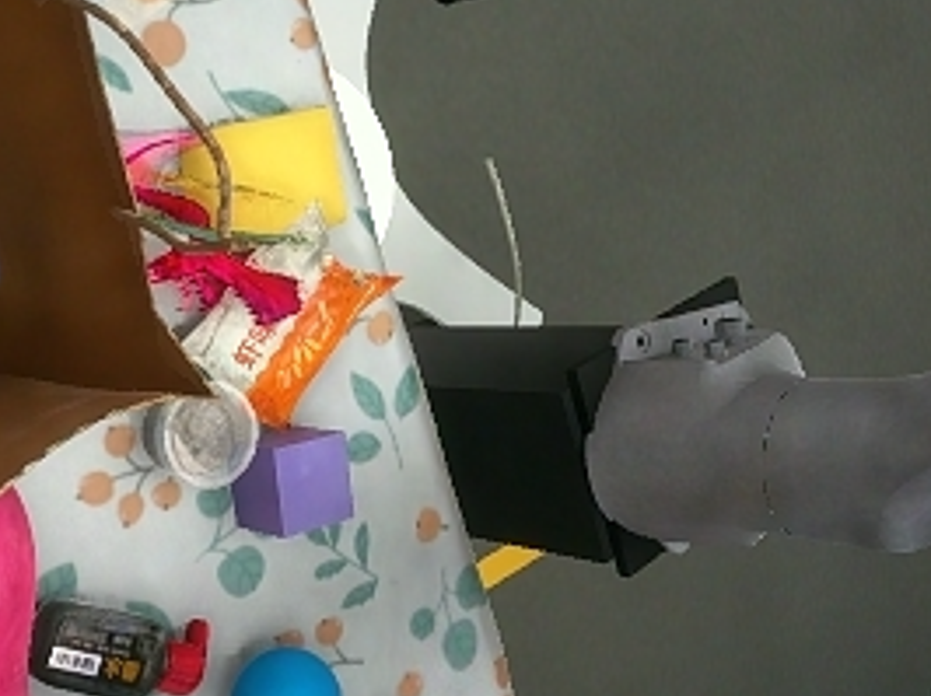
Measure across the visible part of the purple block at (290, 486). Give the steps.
Actual span ≈ 6.1 cm
Edge pixels: (284, 430), (296, 534)
Span in the image = √((296 - 284)² + (534 - 430)²) = 105 px
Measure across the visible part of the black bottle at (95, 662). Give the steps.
Actual span ≈ 4.5 cm
Edge pixels: (89, 695), (107, 608)
Span in the image = √((107 - 89)² + (695 - 608)²) = 89 px
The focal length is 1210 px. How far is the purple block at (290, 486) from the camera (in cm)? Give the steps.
Distance from the camera = focal length × actual span / span in the image = 1210 × 6.1 / 105 = 70.3 cm
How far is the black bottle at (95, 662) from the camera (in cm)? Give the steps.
Distance from the camera = focal length × actual span / span in the image = 1210 × 4.5 / 89 = 61.2 cm
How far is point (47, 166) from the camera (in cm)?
49.0
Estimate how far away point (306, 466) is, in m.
0.681
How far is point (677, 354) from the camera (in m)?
0.901
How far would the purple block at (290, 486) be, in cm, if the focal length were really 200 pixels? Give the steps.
Distance from the camera = focal length × actual span / span in the image = 200 × 6.1 / 105 = 11.6 cm
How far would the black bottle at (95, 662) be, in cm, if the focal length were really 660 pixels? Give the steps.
Distance from the camera = focal length × actual span / span in the image = 660 × 4.5 / 89 = 33.4 cm
